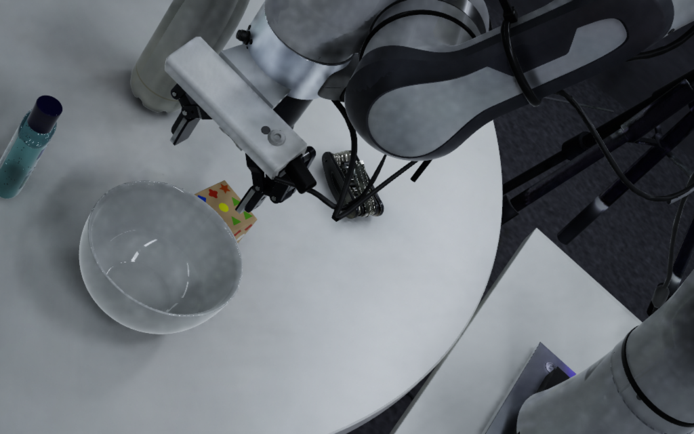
* **viewer distance to the bowl seen at (x=181, y=264):** 1.27 m
* **the bowl seen at (x=181, y=264) distance from the spot at pixel (x=223, y=359):** 0.10 m
* **closest between the spot at pixel (x=202, y=179) and the spot at pixel (x=125, y=420):** the spot at pixel (x=125, y=420)
* **d_depth(the spot at pixel (x=223, y=359), the spot at pixel (x=395, y=5)):** 0.19 m
* **farthest of the spot at pixel (x=45, y=246) and the spot at pixel (x=455, y=1):** the spot at pixel (x=45, y=246)
* **distance from the spot at pixel (x=125, y=420) to the spot at pixel (x=45, y=246):** 0.19 m
